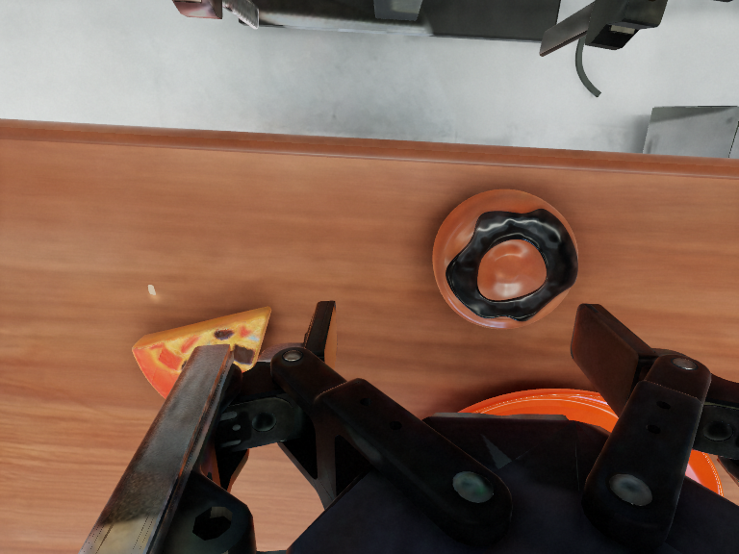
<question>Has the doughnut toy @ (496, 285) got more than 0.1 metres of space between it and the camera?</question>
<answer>yes</answer>
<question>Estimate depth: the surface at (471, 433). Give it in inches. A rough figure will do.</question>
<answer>4 inches from the camera.</answer>
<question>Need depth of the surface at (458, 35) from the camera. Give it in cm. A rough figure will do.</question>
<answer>About 80 centimetres.</answer>
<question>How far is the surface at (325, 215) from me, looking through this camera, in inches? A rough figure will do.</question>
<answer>The surface at (325, 215) sits about 8 inches away.</answer>
